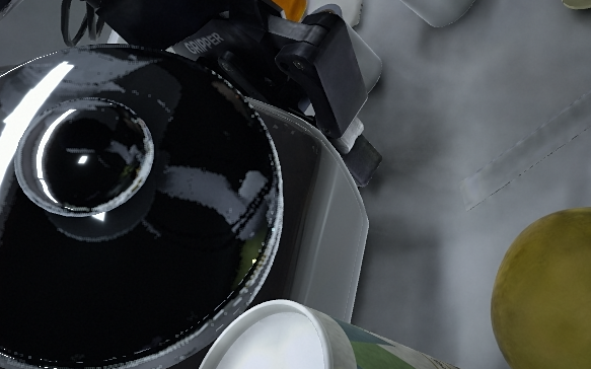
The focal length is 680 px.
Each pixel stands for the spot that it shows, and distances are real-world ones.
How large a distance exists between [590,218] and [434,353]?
11.3 centimetres

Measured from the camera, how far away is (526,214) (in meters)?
0.297

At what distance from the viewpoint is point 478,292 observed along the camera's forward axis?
29.4 centimetres

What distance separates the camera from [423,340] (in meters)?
0.303

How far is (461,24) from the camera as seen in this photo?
0.396m

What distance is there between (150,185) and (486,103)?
19.3 cm

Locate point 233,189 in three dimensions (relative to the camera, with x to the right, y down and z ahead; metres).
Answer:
(-0.021, 0.002, 0.235)

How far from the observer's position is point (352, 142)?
0.348 meters

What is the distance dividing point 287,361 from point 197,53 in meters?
0.197

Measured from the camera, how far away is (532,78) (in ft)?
1.096

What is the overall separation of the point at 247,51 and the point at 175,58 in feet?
0.184

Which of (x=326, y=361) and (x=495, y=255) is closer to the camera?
(x=326, y=361)

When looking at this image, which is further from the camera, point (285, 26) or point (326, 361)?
point (285, 26)

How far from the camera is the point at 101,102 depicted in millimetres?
222

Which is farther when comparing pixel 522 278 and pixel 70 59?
pixel 70 59

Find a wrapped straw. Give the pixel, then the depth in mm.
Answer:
[507,172], 315 mm

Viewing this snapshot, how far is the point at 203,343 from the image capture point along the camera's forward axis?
0.225 meters

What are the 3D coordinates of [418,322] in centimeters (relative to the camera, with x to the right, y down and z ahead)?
(5.5, 6.3, 31.0)
